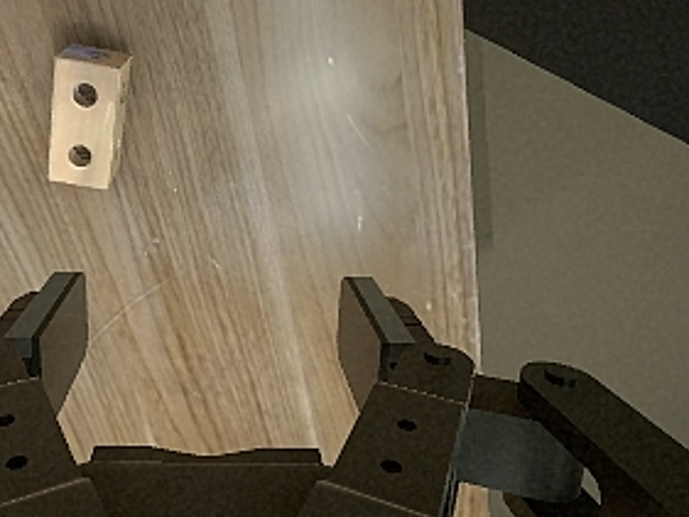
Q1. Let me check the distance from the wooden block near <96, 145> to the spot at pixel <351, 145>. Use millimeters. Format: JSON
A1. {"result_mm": 130}

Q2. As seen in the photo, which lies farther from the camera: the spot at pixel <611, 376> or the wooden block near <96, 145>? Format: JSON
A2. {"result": "spot at pixel <611, 376>"}

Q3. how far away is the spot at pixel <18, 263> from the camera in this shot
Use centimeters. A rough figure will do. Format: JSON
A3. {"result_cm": 33}

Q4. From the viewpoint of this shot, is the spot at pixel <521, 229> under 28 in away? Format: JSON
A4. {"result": false}

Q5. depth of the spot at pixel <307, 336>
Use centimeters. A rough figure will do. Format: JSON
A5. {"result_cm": 38}

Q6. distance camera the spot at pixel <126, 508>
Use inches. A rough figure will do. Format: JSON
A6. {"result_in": 3}

